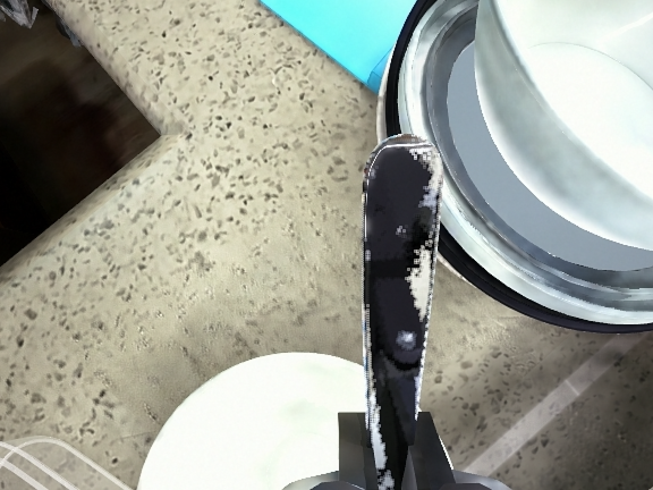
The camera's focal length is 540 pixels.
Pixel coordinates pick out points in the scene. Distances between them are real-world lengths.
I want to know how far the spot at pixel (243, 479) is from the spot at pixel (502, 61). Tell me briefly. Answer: ~21.7cm
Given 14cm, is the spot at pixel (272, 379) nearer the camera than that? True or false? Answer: false
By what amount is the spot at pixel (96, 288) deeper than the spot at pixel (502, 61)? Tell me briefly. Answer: Looks like 13.3cm.
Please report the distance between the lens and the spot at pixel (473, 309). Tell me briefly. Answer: Maybe 27.6cm.
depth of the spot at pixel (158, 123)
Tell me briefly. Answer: Somewhere near 29.7cm.
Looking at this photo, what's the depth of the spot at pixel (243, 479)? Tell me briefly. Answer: Around 26.1cm.
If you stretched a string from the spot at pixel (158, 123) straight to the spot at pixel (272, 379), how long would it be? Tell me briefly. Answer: My estimate is 15.6cm.
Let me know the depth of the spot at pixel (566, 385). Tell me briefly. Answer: About 27.1cm.
